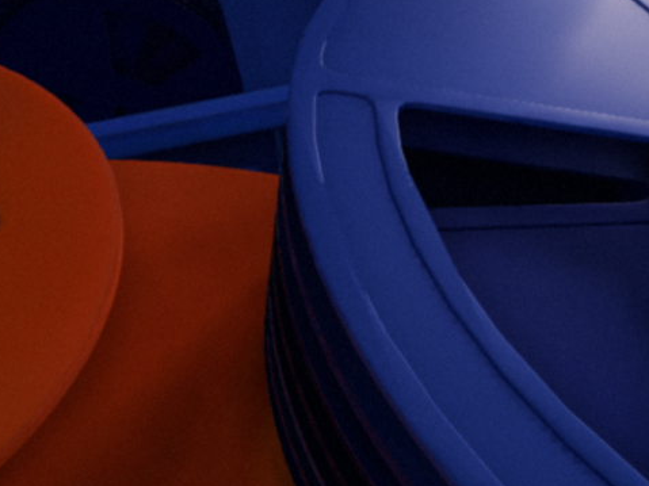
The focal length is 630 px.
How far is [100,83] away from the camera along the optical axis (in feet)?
2.586

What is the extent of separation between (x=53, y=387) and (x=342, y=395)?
0.124 meters

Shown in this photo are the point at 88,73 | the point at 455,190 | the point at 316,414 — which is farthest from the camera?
the point at 88,73

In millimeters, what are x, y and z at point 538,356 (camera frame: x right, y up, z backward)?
(52, -28, -154)

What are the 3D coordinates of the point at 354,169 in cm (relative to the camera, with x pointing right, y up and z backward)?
(0.7, 1.8, -16.0)

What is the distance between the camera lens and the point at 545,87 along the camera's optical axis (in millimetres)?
193

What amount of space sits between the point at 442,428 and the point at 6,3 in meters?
0.808

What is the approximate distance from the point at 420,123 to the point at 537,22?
0.058 metres

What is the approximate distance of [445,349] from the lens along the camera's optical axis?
13.0 centimetres

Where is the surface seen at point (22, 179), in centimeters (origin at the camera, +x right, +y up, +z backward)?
(-13.8, 2.9, -28.4)

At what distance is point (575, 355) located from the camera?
0.512ft

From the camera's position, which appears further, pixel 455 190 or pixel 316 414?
pixel 455 190

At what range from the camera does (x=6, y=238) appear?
26.3 cm

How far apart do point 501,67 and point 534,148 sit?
0.027 meters

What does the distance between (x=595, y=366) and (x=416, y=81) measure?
0.302 feet

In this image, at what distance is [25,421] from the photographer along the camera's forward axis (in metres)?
0.216

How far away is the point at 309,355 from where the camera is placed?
0.163m

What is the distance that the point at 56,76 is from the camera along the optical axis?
30.25 inches

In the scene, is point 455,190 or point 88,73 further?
point 88,73

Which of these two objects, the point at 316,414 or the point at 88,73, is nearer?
the point at 316,414

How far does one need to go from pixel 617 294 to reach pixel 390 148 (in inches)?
2.83

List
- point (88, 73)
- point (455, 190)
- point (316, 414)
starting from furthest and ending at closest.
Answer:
point (88, 73) > point (455, 190) > point (316, 414)

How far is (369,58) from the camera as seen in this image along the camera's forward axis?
0.625 ft
